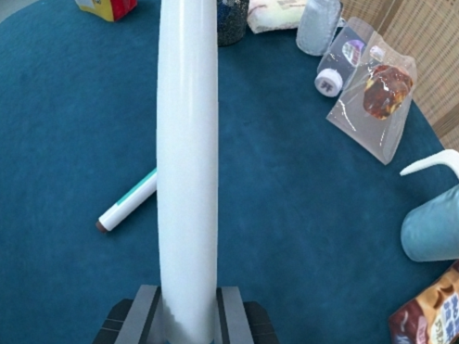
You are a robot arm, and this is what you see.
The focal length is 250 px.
### Please say distance from gripper finger tip until the light blue cup located at (439,236). Roughly is fine.
0.23 meters

### Please say distance from gripper finger tip until the brown biscuit snack packet located at (408,324). Roughly is fine.
0.24 meters

### Please say distance from gripper finger tip until the black pen cup located at (236,32). Roughly is fine.
0.33 meters

### Please say distance from gripper finger tip until the clear bag located at (378,70). Roughly is fine.
0.31 meters

